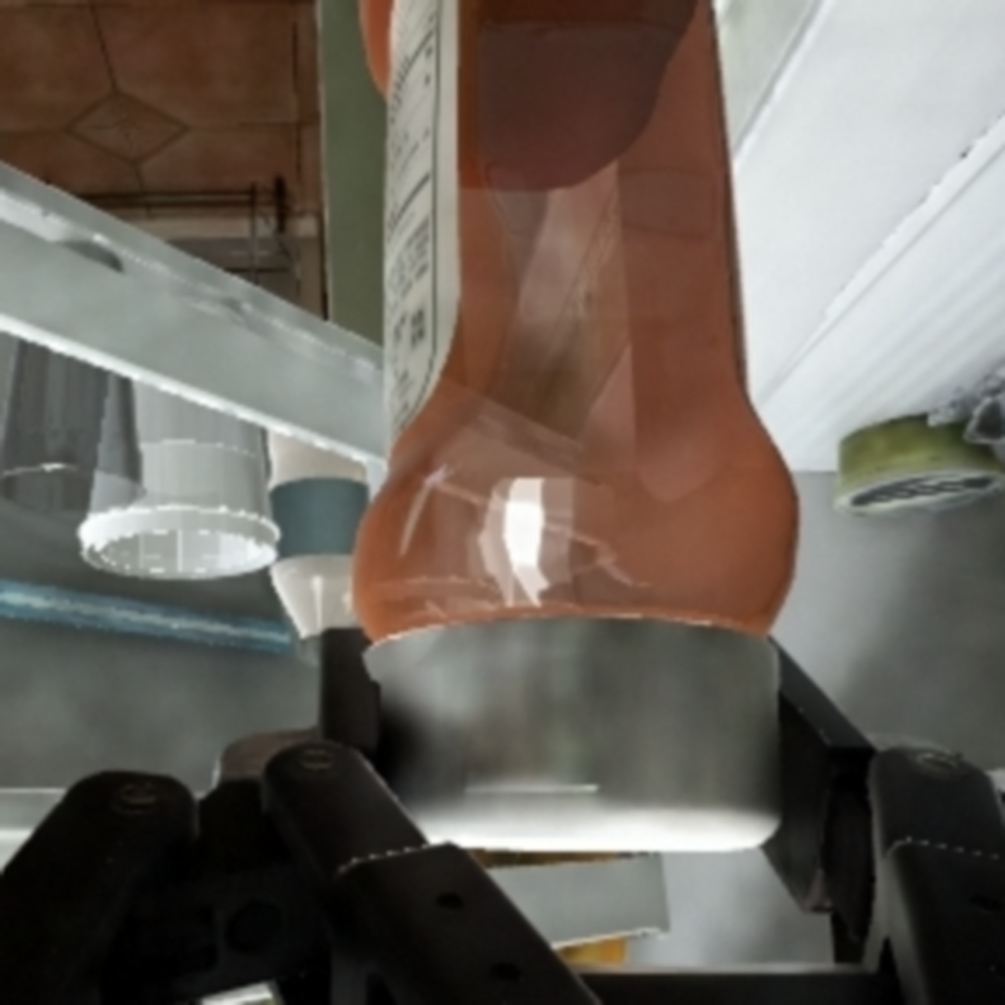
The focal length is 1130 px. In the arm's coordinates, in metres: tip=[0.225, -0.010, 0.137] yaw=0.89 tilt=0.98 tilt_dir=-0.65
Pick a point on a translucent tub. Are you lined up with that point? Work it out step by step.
Translucent tub: pixel (127, 553)
Going straight down, the gripper lands at: (490, 128)
Offset right in the image ≈ -0.118 m
Offset up in the image ≈ -0.375 m
Image right, in the arm's axes = (cos(yaw), sin(yaw)) = (cos(0.89), sin(0.89)) = (0.629, 0.777)
Image up, in the arm's axes = (-sin(yaw), cos(yaw)) = (-0.777, 0.629)
Move = offset right × image right + offset up × image up = -0.118 × (0.629, 0.777) + (-0.375) × (-0.777, 0.629) = (0.217, -0.328) m
Goal = tip + move = (0.225, -0.010) + (0.217, -0.328) = (0.442, -0.338) m
Length of the move = √(0.217² + (-0.328)²) = 0.393 m
Lined up (within 0.02 m)? 0.393 ≥ 0.02, so no
